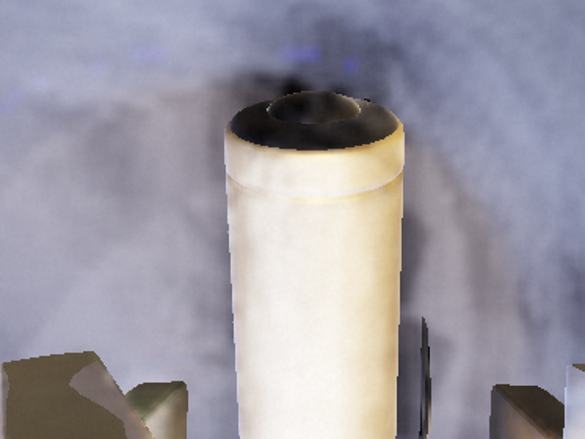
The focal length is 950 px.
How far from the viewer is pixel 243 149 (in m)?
0.12

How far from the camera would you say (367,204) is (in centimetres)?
11.9

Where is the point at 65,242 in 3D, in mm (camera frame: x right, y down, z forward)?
(-35, 3, 146)

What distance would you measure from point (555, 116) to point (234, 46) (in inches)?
1.76

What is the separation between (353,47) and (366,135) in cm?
1.8

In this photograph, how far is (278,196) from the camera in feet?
0.39

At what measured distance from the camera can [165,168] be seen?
14.1cm

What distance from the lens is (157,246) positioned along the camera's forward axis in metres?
0.15

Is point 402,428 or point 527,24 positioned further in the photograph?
point 402,428

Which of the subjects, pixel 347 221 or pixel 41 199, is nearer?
pixel 347 221

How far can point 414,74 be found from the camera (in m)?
0.13

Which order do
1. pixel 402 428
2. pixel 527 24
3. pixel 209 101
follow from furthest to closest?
pixel 402 428, pixel 209 101, pixel 527 24

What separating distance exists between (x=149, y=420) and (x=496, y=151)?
0.06m

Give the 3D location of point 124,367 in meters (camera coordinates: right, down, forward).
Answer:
(-0.027, 0.024, 0.154)

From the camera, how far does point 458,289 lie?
14.8 centimetres

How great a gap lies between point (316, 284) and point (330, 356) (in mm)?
11

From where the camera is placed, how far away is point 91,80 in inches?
5.29

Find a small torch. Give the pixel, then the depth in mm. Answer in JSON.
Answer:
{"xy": [347, 245], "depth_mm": 119}
